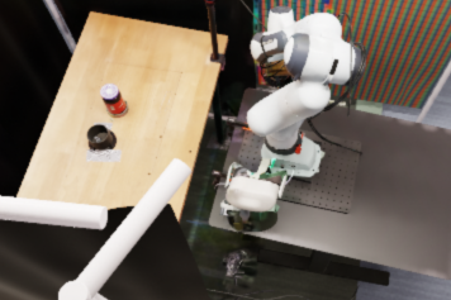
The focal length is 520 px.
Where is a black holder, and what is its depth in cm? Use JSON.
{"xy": [103, 129], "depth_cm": 198.0}
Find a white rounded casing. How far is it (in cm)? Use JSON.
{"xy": [246, 191], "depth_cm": 171.3}
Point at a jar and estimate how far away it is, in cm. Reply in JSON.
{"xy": [115, 104], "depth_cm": 195.8}
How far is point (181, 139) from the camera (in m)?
2.013
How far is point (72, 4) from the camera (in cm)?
222.1
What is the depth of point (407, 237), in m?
1.921
